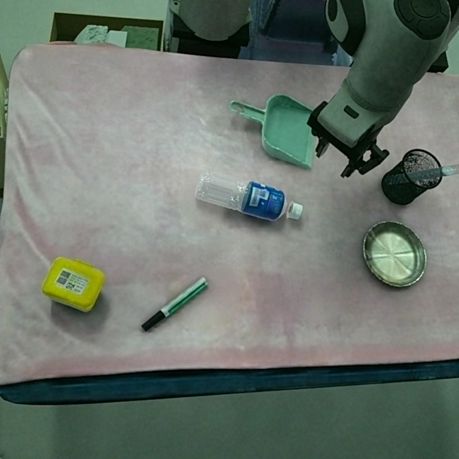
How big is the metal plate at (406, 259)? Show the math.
Actual span ~ 14.0 cm
Edge pixels: (369, 229), (419, 278)
Span in pixels = sqrt((419 - 369)**2 + (278 - 229)**2) = 70 px
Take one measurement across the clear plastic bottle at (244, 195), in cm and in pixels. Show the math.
Actual span ~ 6.2 cm
Edge pixels: (240, 211), (249, 180)
Span in pixels = sqrt((249 - 240)**2 + (211 - 180)**2) = 32 px
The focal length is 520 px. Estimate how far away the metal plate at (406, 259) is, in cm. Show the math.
Distance from the camera = focal length * actual span / span in pixels = 520 * 14.0 / 70 = 104.0 cm
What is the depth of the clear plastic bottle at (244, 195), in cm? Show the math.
Distance from the camera = focal length * actual span / span in pixels = 520 * 6.2 / 32 = 100.8 cm
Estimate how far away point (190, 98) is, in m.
1.091
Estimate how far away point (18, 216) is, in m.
0.929
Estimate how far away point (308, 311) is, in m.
0.985
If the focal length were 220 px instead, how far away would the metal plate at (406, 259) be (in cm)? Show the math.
Distance from the camera = focal length * actual span / span in pixels = 220 * 14.0 / 70 = 44.0 cm
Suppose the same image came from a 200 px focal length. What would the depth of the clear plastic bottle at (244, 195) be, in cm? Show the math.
Distance from the camera = focal length * actual span / span in pixels = 200 * 6.2 / 32 = 38.8 cm
